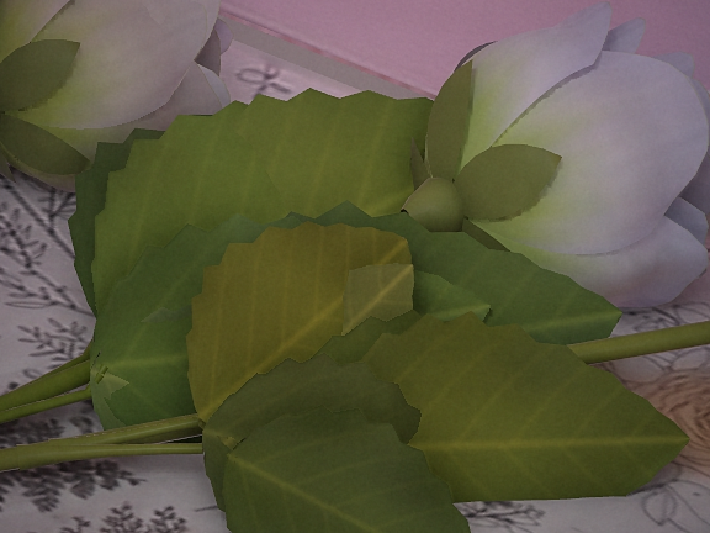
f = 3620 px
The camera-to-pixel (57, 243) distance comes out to 0.755 meters.
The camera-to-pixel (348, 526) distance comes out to 0.669 meters.
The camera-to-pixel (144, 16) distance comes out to 0.760 meters.
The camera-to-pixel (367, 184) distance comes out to 0.743 meters.
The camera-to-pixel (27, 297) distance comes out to 0.735 meters.
